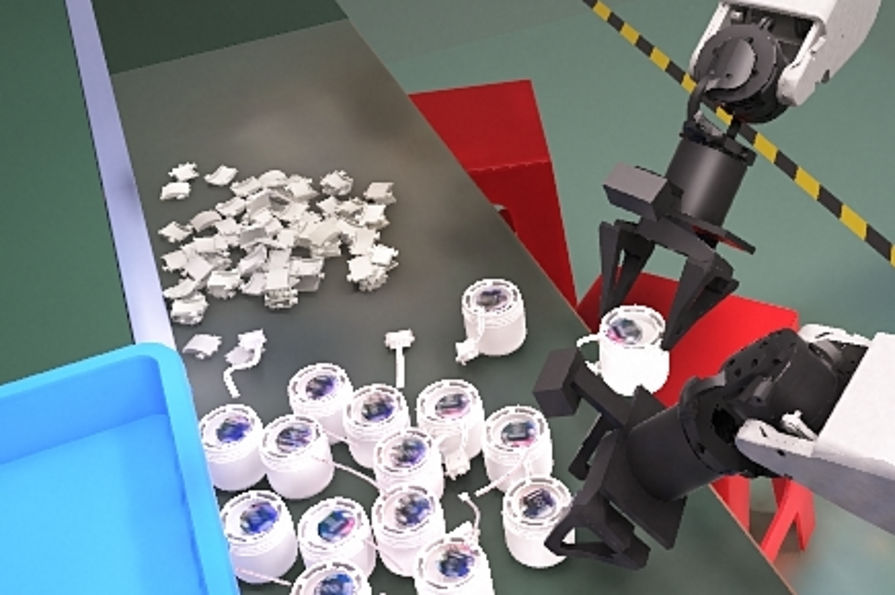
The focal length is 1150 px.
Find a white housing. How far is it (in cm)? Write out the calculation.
Pixel: (259, 518)
Edge pixels: (250, 492), (271, 580)
Apparent size = sqrt((271 - 250)^2 + (580 - 492)^2) = 90 px
True size: about 6.9 cm
Depth = focal length * true size / apparent size = 1150 * 6.9 / 90 = 88.2 cm
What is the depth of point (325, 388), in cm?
96.7
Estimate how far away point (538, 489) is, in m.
0.869
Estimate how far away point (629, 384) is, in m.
0.893
